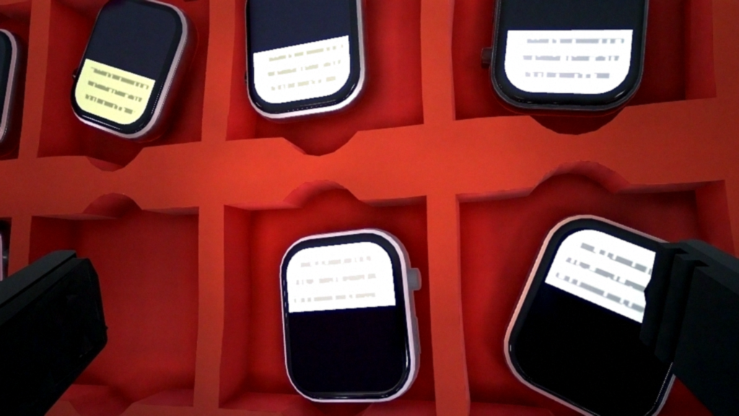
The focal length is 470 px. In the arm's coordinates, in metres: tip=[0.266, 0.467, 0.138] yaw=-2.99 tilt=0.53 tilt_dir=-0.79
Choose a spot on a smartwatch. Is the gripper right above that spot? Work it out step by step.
Smartwatch: at (372, 336)
Going straight down, the gripper lands at: (446, 276)
Offset right in the image ~ -0.023 m
Offset up in the image ~ -0.018 m
Image right, in the arm's axes = (cos(yaw), sin(yaw)) = (cos(-2.99), sin(-2.99)) = (-0.989, -0.151)
Image up, in the arm's axes = (-sin(yaw), cos(yaw)) = (0.151, -0.989)
Move = offset right * image right + offset up * image up = -0.023 * (-0.989, -0.151) + (-0.018) * (0.151, -0.989) = (0.020, 0.021) m
Target = tip + move = (0.266, 0.467) + (0.020, 0.021) = (0.286, 0.488) m
Distance to move = sqrt(0.020**2 + 0.021**2) = 0.029 m
Lined up (within 0.02 m)? 0.029 >= 0.02, so no
